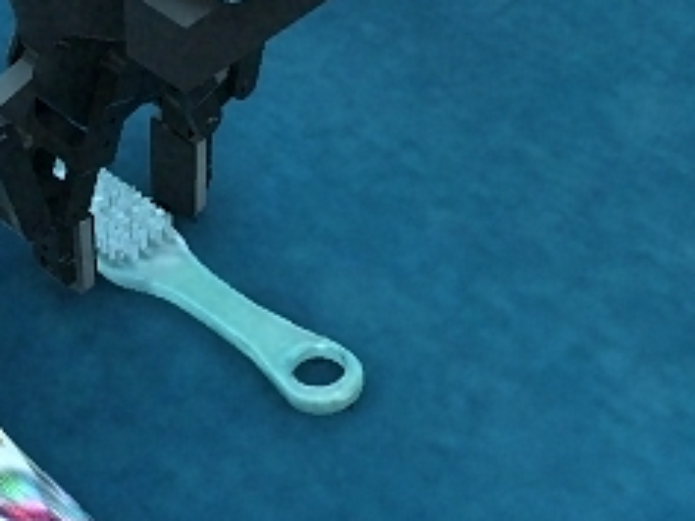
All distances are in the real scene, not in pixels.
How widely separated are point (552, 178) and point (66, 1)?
0.236m

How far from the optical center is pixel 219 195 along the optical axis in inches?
33.41

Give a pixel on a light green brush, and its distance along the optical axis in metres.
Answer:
(151, 254), 0.817 metres

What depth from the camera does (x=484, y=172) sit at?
2.832 ft

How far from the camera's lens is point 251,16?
0.668 metres

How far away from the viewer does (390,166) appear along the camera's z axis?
864 millimetres

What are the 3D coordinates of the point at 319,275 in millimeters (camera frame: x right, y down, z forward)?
(-10, 5, 822)

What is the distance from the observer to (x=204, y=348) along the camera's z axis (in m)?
0.795

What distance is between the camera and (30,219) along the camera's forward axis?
29.62 inches

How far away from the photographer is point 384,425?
30.43 inches

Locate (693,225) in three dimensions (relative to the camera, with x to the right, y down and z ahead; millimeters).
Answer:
(131, -13, 847)

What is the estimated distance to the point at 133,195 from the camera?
82.6 centimetres
